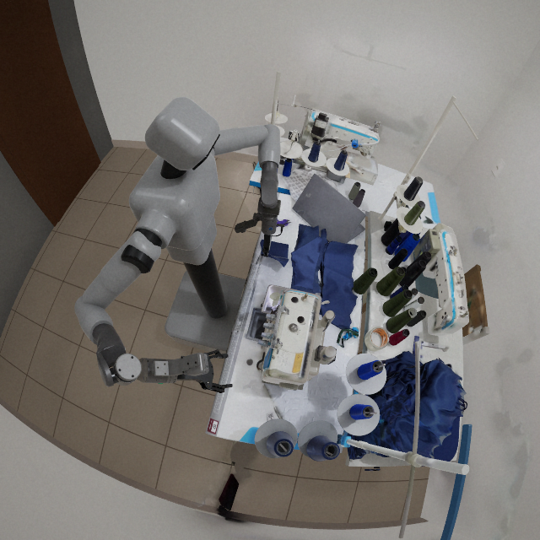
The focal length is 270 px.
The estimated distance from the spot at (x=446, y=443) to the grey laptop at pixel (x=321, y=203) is 1.18m.
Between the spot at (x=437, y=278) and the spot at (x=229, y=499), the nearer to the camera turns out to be the spot at (x=437, y=278).
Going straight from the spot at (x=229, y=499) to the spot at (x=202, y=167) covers 1.81m.
